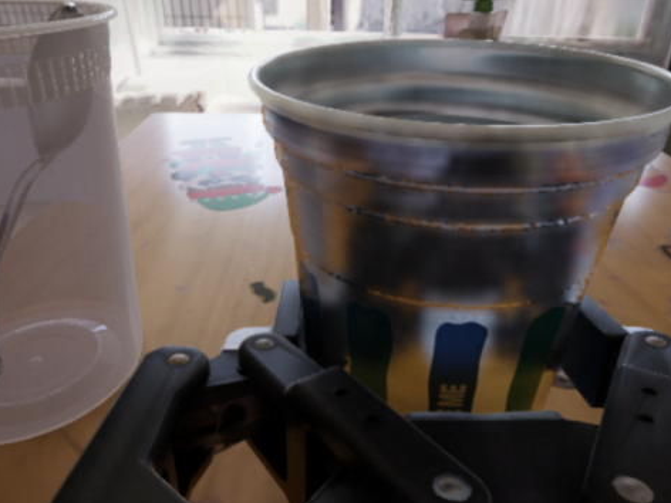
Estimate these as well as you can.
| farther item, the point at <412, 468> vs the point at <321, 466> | The point at <321, 466>. |
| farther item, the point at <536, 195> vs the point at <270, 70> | The point at <270, 70>. |
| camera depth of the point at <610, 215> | 0.105 m. |
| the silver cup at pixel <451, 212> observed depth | 0.092 m. |
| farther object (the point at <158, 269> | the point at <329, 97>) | The point at <158, 269>. |
